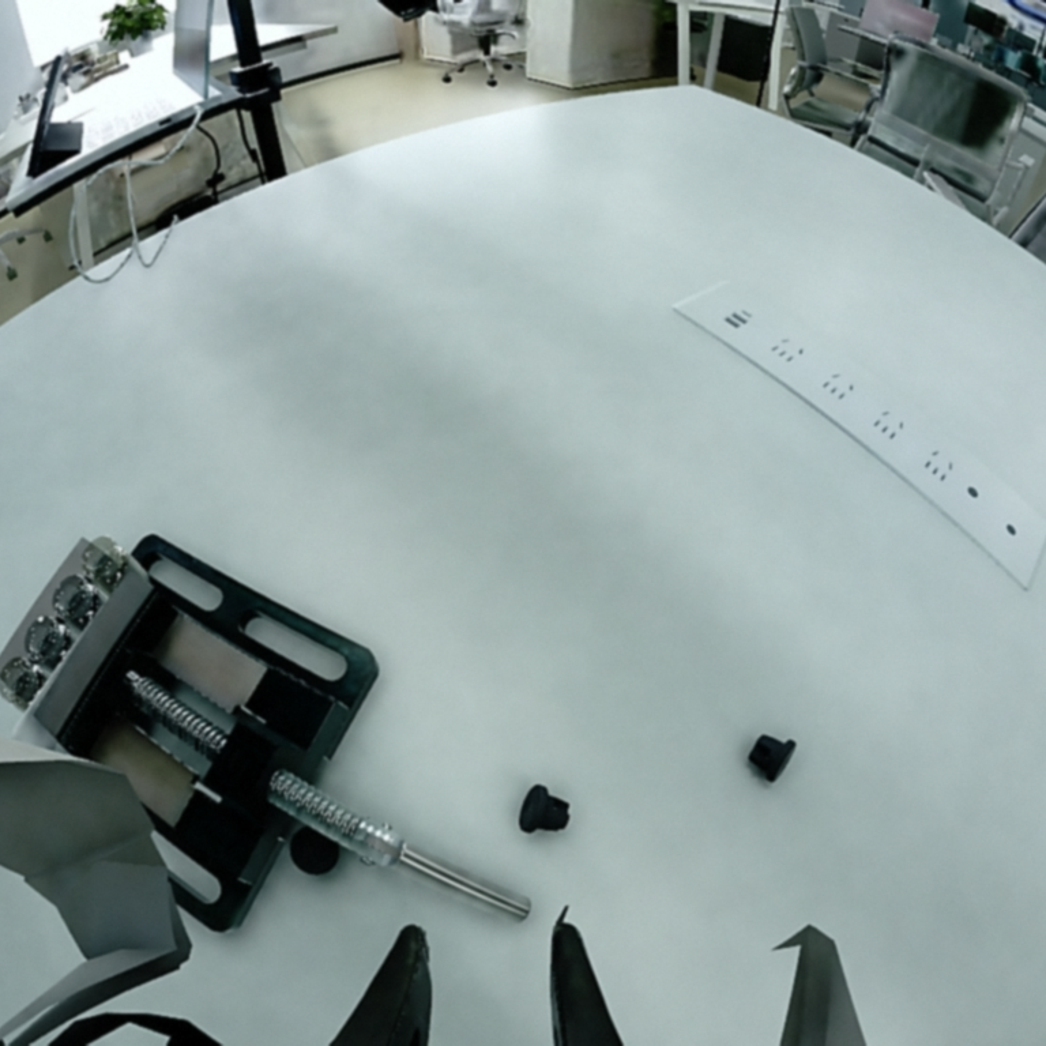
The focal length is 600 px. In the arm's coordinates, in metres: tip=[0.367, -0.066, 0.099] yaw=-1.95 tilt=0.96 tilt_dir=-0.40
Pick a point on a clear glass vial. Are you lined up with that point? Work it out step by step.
Clear glass vial: at (104, 574)
Going straight down, the gripper lands at: (504, 915)
Offset right in the picture ≈ -0.167 m
Offset up in the picture ≈ 0.109 m
Picture right, in the arm's axes = (cos(yaw), sin(yaw)) = (cos(-1.95), sin(-1.95)) = (-0.370, -0.929)
Picture up, in the arm's axes = (-sin(yaw), cos(yaw)) = (0.929, -0.370)
Move = offset right · picture right + offset up · picture up = -0.167 · (-0.370, -0.929) + 0.109 · (0.929, -0.370) = (0.163, 0.115) m
Target = tip + move = (0.367, -0.066) + (0.163, 0.115) = (0.530, 0.049) m
Length of the move = √(0.163² + 0.115²) = 0.199 m
Lined up (within 0.02 m)? 0.199 ≥ 0.02, so no
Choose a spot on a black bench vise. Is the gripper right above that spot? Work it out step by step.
Black bench vise: at (288, 702)
Going straight down, the gripper lands at: (504, 915)
Offset right in the picture ≈ -0.083 m
Offset up in the picture ≈ 0.073 m
Picture right, in the arm's axes = (cos(yaw), sin(yaw)) = (cos(-1.95), sin(-1.95)) = (-0.370, -0.929)
Picture up, in the arm's axes = (-sin(yaw), cos(yaw)) = (0.929, -0.370)
Move = offset right · picture right + offset up · picture up = -0.083 · (-0.370, -0.929) + 0.073 · (0.929, -0.370) = (0.099, 0.050) m
Target = tip + move = (0.367, -0.066) + (0.099, 0.050) = (0.466, -0.016) m
Length of the move = √(0.099² + 0.050²) = 0.111 m
Lined up (within 0.02 m)? 0.111 ≥ 0.02, so no
